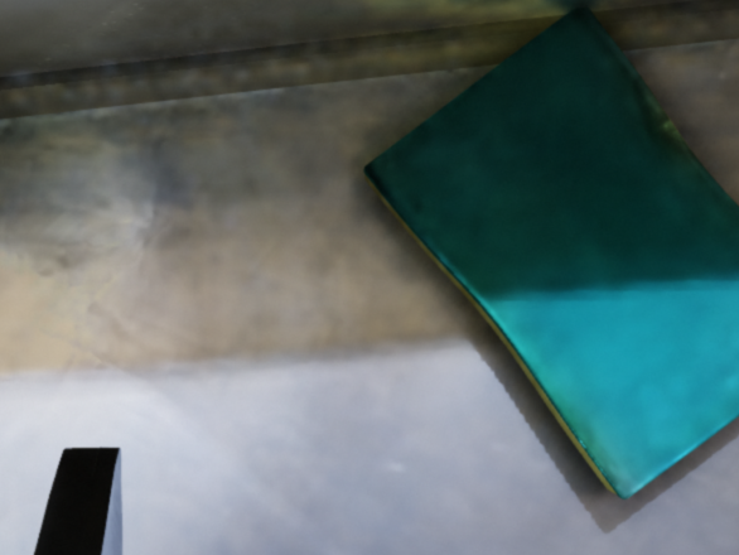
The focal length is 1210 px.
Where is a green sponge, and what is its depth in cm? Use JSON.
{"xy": [647, 318], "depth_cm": 32.3}
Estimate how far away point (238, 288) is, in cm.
34.7
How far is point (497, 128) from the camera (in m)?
0.33
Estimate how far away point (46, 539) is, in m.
0.13
